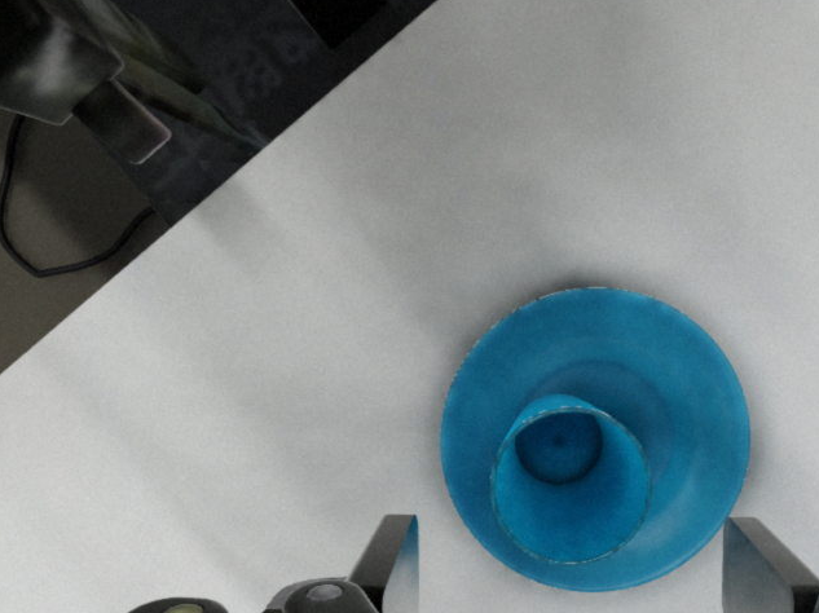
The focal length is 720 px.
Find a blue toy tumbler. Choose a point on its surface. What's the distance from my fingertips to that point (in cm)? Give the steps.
Where the fingertips would meet: pixel (567, 549), depth ≈ 15.5 cm
Blue toy tumbler: pixel (562, 477), depth ≈ 23.3 cm
Ahead = object depth - fingertip depth = 23.3 - 15.5 = 7.8 cm
Right of the fingertips ≈ 0.4 cm
Down from the fingertips ≈ 0.0 cm
Distance = sqrt(ahead^2 + right^2 + down^2) = sqrt(7.8^2 + 0.4^2 + 0.0^2) = 7.8 cm
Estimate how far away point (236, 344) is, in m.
0.237
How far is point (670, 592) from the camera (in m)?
0.244
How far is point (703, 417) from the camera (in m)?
0.235
